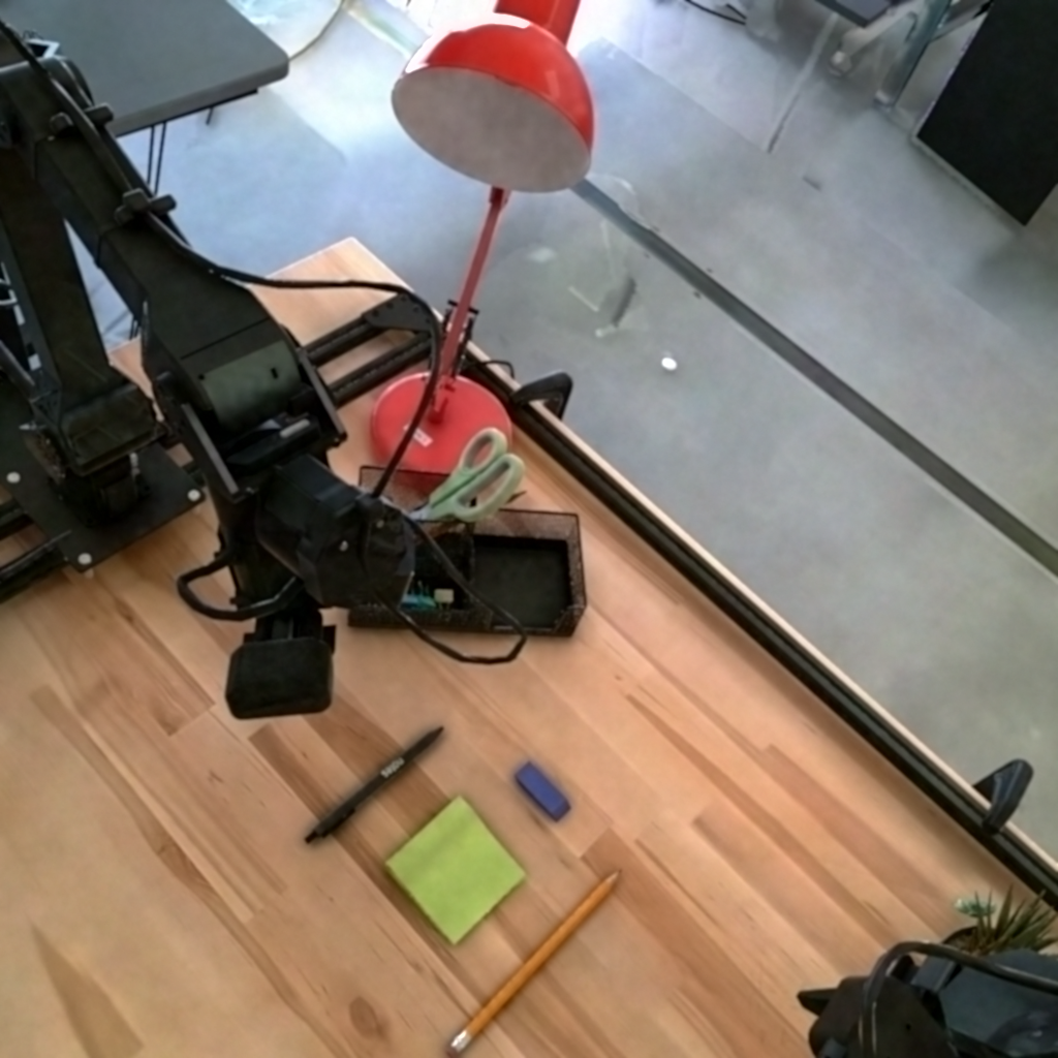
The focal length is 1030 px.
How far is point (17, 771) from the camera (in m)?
0.773
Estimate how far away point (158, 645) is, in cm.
85.1
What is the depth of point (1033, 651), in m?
2.082
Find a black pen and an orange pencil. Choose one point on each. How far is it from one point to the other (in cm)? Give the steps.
Black pen: pixel (355, 799), depth ≈ 80.2 cm
Orange pencil: pixel (577, 915), depth ≈ 78.8 cm
Offset across the image ≈ 19.1 cm
Depth offset = 80.2 - 78.8 = 1.4 cm
Straight-line distance = √(offset across the image² + depth offset²) = √(19.1² + 1.4²) = 19.2 cm
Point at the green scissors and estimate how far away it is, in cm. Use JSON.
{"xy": [455, 504], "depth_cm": 85.6}
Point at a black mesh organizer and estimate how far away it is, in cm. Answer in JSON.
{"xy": [509, 563], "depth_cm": 96.0}
